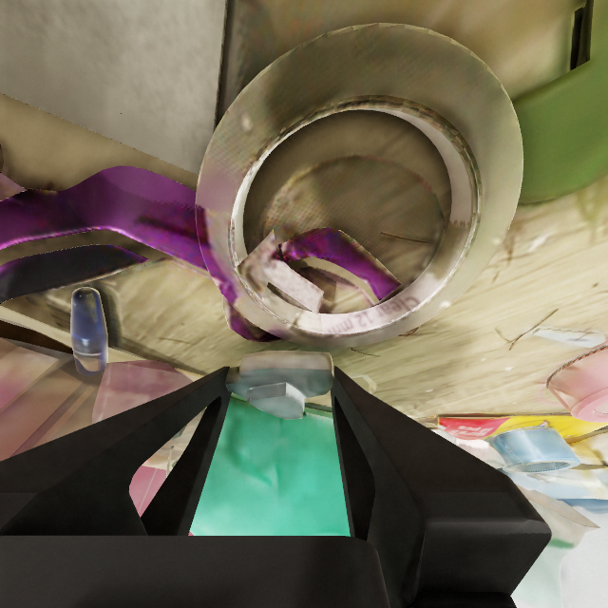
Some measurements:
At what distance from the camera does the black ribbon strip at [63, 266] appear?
7.5 cm

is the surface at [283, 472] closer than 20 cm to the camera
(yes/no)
Yes

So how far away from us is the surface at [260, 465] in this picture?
12.1 cm

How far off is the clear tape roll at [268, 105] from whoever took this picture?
4.5 cm

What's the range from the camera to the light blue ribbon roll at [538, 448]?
18.1 cm

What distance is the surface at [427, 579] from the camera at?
3.6 cm

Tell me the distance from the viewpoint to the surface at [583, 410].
13.0 cm

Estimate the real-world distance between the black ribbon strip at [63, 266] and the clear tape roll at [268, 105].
8.8 cm

